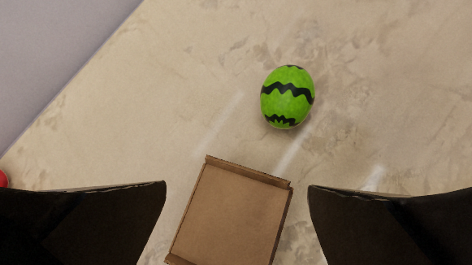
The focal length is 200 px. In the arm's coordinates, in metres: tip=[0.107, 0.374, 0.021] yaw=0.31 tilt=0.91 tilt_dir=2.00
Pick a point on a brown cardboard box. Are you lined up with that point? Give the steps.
Brown cardboard box: pixel (218, 230)
Spot straight below the gripper: (256, 191)
Error right in the image ≈ -0.041 m
Error up in the image ≈ -0.038 m
Image right, in the arm's axes = (cos(yaw), sin(yaw)) = (cos(0.31), sin(0.31)) = (0.952, 0.305)
Image up, in the arm's axes = (-sin(yaw), cos(yaw)) = (-0.305, 0.952)
Move = error right · image right + error up · image up = -0.041 · (0.952, 0.305) + (-0.038) · (-0.305, 0.952) = (-0.027, -0.049) m
New position = tip + move = (0.107, 0.374) + (-0.027, -0.049) = (0.080, 0.325) m
Length of the move = √((-0.027)² + (-0.049)²) = 0.056 m
Lined up (within 0.02 m)? 0.056 ≥ 0.02, so no
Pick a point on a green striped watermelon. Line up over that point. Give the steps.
Green striped watermelon: pixel (276, 92)
Spot straight below the gripper: (256, 191)
Error right in the image ≈ 0.026 m
Error up in the image ≈ 0.114 m
Image right, in the arm's axes = (cos(yaw), sin(yaw)) = (cos(0.31), sin(0.31)) = (0.952, 0.305)
Image up, in the arm's axes = (-sin(yaw), cos(yaw)) = (-0.305, 0.952)
Move = error right · image right + error up · image up = 0.026 · (0.952, 0.305) + 0.114 · (-0.305, 0.952) = (-0.010, 0.116) m
New position = tip + move = (0.107, 0.374) + (-0.010, 0.116) = (0.097, 0.490) m
Length of the move = √((-0.010)² + 0.116²) = 0.116 m
Lined up to begin with (within 0.02 m)? 0.116 ≥ 0.02, so no
